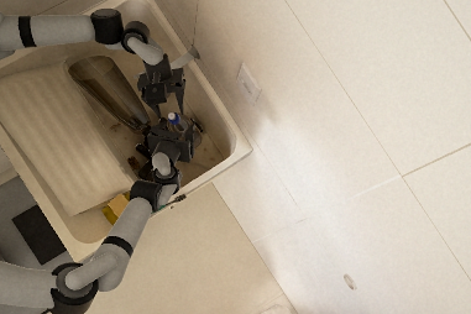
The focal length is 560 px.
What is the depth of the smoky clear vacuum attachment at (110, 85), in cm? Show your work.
Real size ≈ 26.2 cm
Edges: (81, 59), (150, 122)
Size in the image = √((150 − 81)² + (122 − 59)²) = 93 px
Depth = focal length × real size / size in the image = 560 × 26.2 / 93 = 157.8 cm
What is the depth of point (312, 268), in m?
1.691
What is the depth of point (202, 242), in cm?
232.2
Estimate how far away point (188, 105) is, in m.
1.774
